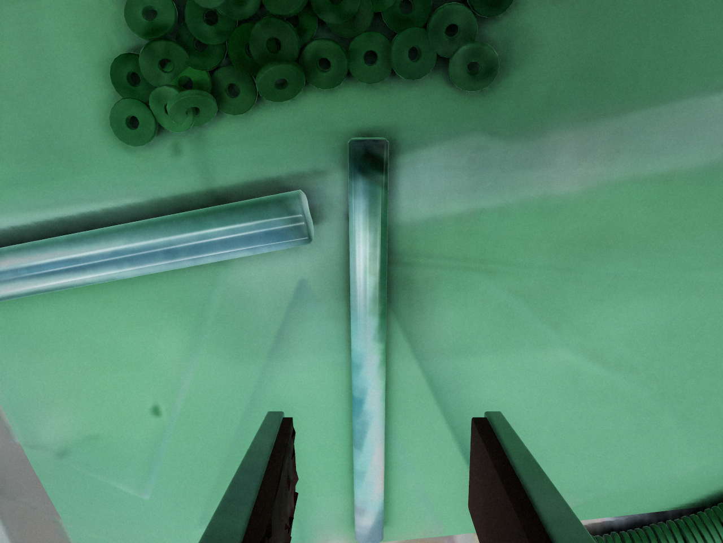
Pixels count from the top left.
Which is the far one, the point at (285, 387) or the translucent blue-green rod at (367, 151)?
the point at (285, 387)
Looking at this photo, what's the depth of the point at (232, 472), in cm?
15.8 centimetres
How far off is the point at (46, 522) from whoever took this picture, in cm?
16.8 centimetres
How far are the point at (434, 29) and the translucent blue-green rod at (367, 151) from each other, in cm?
2.7 centimetres
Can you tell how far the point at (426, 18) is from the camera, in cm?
10.5 centimetres
